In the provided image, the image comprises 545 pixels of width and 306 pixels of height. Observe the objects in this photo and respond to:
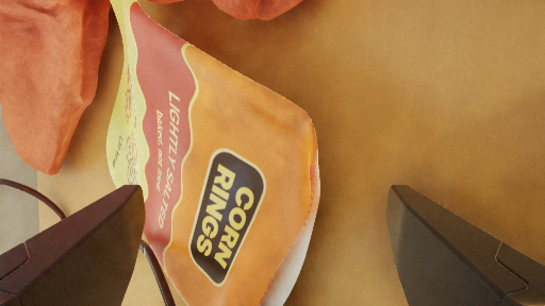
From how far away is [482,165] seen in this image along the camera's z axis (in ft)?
0.387

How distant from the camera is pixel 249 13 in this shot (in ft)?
0.454

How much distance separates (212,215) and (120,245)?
0.066 meters

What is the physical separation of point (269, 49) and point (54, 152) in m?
0.170

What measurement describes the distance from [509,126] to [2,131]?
0.390m

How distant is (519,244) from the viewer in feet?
0.373

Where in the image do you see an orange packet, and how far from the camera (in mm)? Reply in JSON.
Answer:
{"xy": [179, 116], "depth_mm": 163}

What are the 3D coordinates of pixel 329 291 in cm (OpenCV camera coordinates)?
(1.9, 4.6, 15.9)

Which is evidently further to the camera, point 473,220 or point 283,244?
point 283,244

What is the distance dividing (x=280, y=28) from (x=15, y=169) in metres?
0.327

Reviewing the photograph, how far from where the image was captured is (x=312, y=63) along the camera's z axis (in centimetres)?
15.4

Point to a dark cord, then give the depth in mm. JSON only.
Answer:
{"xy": [158, 277], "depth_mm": 184}

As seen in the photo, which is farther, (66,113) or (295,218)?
(66,113)

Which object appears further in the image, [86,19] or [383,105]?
[86,19]

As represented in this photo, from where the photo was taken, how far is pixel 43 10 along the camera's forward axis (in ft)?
0.678

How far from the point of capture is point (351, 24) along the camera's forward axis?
142 millimetres

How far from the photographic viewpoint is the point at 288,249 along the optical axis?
15.0cm

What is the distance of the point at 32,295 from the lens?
0.243 ft

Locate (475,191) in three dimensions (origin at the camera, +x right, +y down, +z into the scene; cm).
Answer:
(5.1, 1.0, 12.0)
